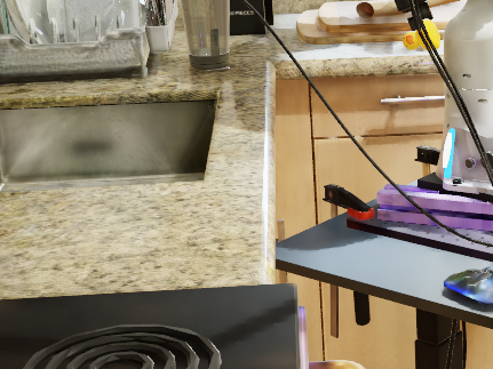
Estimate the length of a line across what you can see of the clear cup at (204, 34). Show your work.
Actual span ~ 7.9 cm
Edges: (185, 34), (228, 34)
Span in the image = 228 - 185 = 43 px
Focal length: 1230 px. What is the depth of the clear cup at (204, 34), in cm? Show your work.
Depth = focal length * actual span / span in the image = 1230 * 7.9 / 43 = 226.0 cm
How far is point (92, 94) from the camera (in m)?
2.123
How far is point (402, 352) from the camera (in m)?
2.607
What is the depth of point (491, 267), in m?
1.599
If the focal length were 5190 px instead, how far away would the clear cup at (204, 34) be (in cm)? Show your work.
Depth = focal length * actual span / span in the image = 5190 * 7.9 / 43 = 953.5 cm
